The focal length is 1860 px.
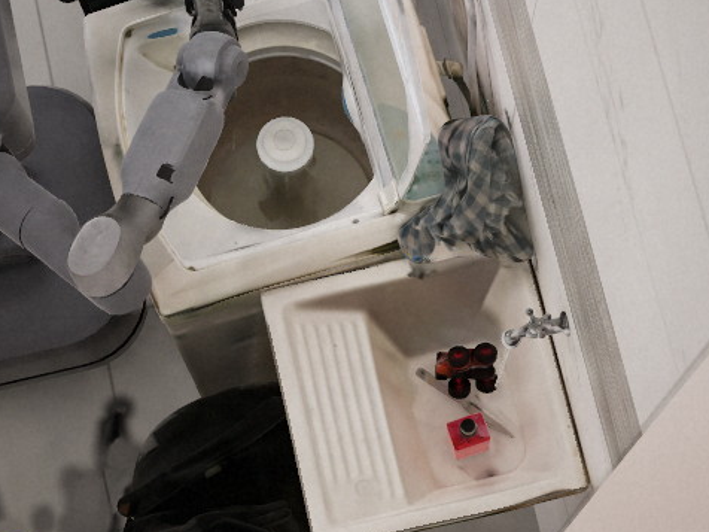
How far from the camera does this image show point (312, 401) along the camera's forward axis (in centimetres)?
305.1

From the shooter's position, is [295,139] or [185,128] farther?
[295,139]

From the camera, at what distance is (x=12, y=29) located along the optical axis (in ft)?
9.777

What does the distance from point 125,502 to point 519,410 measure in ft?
2.399

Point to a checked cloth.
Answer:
(477, 203)

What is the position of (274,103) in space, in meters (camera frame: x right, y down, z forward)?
(-0.156, -0.317, 3.644)

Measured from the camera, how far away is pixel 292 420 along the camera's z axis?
3.026 metres

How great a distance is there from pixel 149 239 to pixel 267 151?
644mm

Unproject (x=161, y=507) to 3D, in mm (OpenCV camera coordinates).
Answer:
(-352, 441, 3406)

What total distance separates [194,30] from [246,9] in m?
0.433

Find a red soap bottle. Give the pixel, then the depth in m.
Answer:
(472,447), 3.153 m

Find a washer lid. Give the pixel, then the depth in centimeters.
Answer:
(376,21), 290.1 centimeters

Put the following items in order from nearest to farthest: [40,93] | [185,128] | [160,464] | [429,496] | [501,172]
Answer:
[185,128] → [501,172] → [429,496] → [160,464] → [40,93]

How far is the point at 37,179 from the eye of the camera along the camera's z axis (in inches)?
147.95

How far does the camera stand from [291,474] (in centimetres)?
335.5

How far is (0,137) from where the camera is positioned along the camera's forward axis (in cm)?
285.7

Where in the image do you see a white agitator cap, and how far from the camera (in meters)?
(276,146), 3.244 meters

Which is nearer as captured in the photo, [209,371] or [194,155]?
[194,155]

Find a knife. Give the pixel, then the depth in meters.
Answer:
(429, 379), 3.272 meters

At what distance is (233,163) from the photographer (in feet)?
12.046

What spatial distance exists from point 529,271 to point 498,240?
0.366 feet

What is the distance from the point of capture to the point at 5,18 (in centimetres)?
291.0
